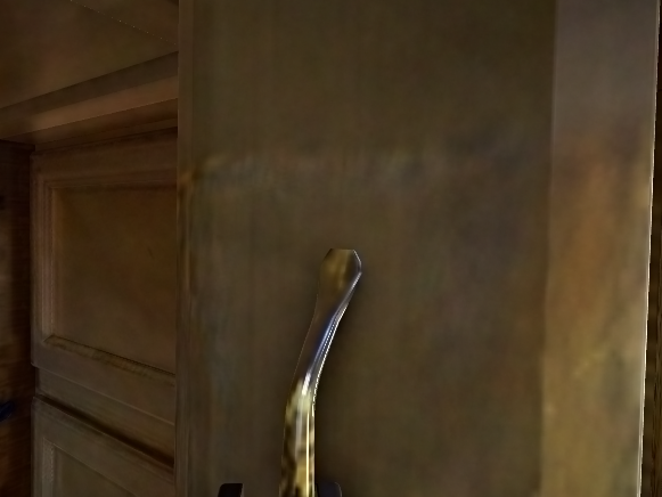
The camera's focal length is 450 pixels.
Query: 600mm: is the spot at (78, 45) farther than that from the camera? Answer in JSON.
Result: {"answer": false}
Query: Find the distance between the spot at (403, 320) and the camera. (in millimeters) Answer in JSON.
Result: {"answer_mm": 123}
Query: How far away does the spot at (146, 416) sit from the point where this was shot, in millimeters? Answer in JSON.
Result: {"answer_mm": 542}
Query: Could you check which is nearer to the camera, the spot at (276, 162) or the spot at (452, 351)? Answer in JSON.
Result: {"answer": "spot at (452, 351)"}
